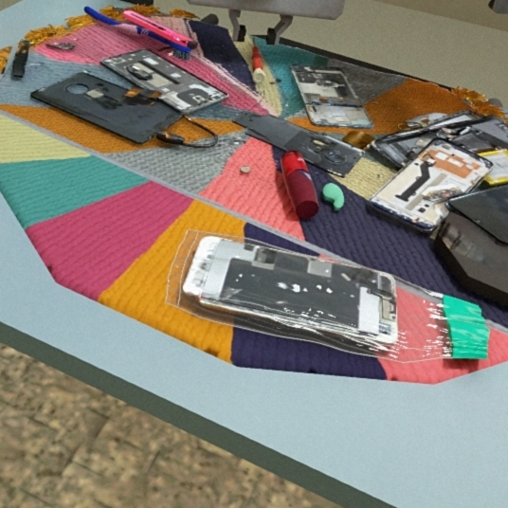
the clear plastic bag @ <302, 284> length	251 mm
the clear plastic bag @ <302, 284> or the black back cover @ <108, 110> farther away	the black back cover
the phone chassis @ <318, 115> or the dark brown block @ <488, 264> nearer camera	the dark brown block
